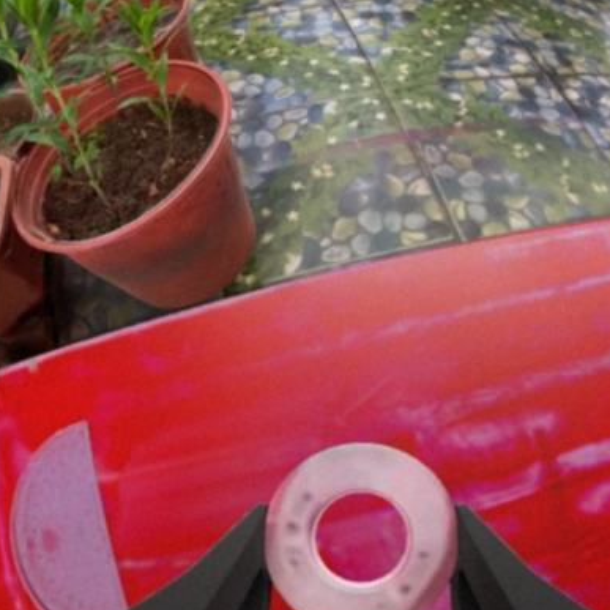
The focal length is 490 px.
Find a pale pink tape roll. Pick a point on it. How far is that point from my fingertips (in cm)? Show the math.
Where the fingertips would meet: pixel (361, 525), depth ≈ 10.9 cm
Pale pink tape roll: pixel (341, 602), depth ≈ 9.6 cm
Forward = object depth - fingertip depth = 9.6 - 10.9 = -1.3 cm
Right of the fingertips ≈ -0.5 cm
Down from the fingertips ≈ 1.4 cm
Straight-line distance = √(forward² + right² + down²) = √((-1.3)² + (-0.5)² + 1.4²) = 2.0 cm
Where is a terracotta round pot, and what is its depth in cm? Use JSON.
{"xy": [194, 262], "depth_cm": 65.3}
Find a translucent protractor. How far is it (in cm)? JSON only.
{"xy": [68, 506], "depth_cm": 19.9}
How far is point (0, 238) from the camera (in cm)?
51.0
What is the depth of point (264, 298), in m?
0.226
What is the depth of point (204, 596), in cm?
6.7
